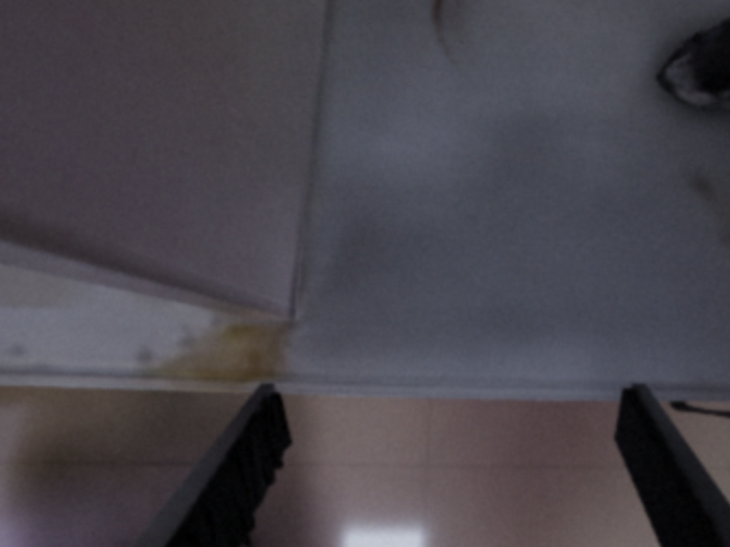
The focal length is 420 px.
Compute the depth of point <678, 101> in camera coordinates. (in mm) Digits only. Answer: 158
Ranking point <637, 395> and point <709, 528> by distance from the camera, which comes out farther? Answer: point <637, 395>
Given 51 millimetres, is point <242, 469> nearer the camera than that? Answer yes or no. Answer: no
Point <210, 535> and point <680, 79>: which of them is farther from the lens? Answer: point <680, 79>
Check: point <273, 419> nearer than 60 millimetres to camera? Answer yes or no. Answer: no
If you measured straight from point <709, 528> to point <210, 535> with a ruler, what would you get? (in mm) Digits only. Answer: 100
